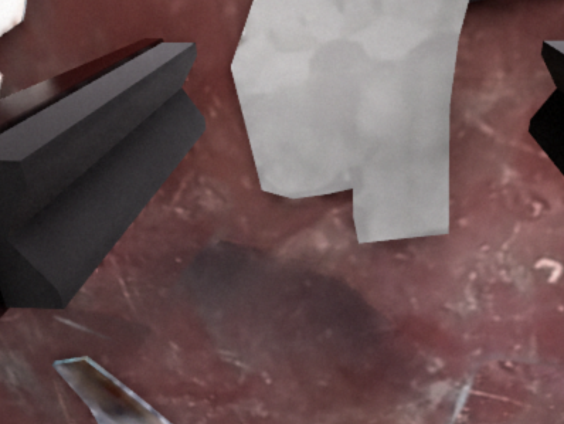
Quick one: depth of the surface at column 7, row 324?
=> 0.194 m
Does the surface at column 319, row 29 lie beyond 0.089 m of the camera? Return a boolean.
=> true
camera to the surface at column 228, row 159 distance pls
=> 0.154 m
